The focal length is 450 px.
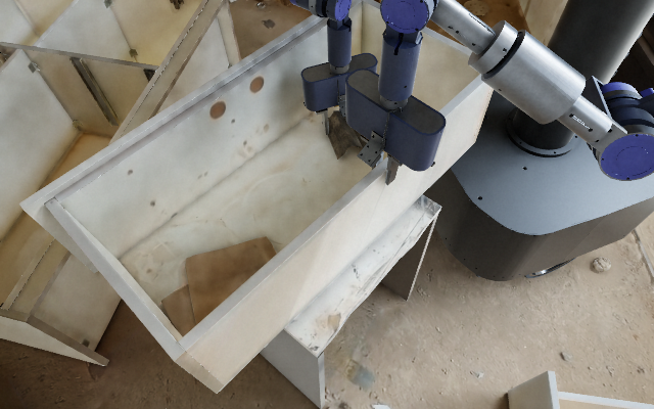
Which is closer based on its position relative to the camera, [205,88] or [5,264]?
[205,88]

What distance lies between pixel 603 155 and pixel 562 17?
540 millimetres

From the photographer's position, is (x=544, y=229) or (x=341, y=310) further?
(x=544, y=229)

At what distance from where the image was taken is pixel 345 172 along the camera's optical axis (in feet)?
3.312

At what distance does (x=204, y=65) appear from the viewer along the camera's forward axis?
1.686m

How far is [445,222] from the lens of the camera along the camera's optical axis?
1.330 m

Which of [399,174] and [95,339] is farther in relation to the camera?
[95,339]

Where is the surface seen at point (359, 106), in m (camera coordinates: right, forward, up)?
(0.047, 0.649, 0.141)

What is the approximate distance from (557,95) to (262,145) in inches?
26.31

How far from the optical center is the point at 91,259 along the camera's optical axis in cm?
66.9

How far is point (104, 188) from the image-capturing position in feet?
2.557

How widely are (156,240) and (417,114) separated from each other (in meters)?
0.606

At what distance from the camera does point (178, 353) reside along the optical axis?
587 mm

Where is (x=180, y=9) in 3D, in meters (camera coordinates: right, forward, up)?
(-0.563, 1.721, 0.747)

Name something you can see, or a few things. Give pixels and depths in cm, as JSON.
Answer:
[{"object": "stand", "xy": [401, 237], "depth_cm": 92.5}]

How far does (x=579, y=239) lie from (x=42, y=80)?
1820 millimetres

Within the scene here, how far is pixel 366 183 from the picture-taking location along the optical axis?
0.726 meters

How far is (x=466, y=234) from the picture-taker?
1.236 meters
